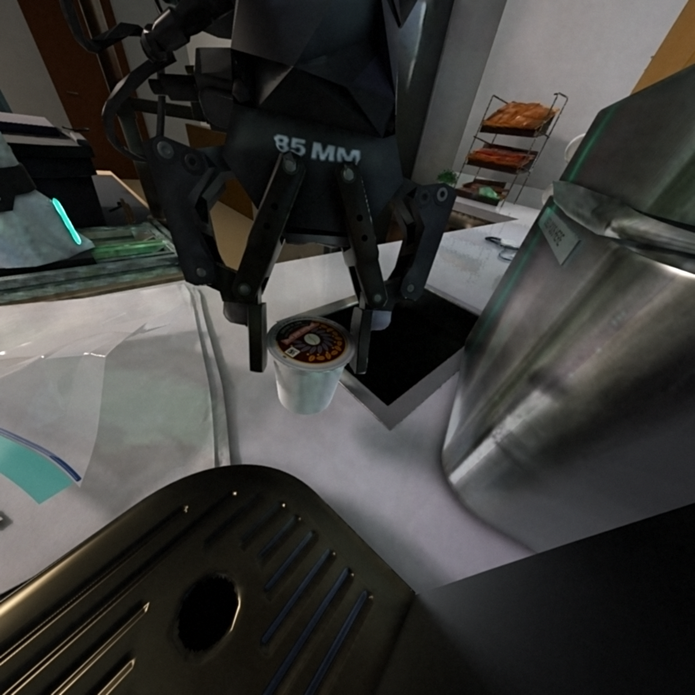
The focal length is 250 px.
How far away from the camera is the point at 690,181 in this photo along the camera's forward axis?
0.237 feet

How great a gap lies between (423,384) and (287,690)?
21.2 centimetres

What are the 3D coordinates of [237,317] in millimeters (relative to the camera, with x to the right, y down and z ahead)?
(-56, -15, 126)

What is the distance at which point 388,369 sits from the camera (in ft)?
1.754

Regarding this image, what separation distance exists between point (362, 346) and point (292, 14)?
128mm

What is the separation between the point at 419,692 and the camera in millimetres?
61

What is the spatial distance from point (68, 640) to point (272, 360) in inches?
7.49

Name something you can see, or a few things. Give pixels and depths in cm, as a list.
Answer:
- snack rack (513, 121): 127.4 cm
- white coffee capsule (330, 347): 13.8 cm
- clear zip bag (50, 377): 14.1 cm

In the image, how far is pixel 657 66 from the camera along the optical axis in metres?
0.287

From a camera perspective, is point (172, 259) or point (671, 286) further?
point (172, 259)

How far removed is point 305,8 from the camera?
83 mm

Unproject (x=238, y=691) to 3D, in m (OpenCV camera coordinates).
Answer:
(-0.036, 0.112, 0.081)

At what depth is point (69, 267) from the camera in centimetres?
47.4

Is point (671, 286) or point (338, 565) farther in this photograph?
point (338, 565)

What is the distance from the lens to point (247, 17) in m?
0.087

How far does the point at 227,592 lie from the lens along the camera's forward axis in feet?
0.328

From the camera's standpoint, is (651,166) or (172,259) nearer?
(651,166)

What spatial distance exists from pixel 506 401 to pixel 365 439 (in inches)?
4.25
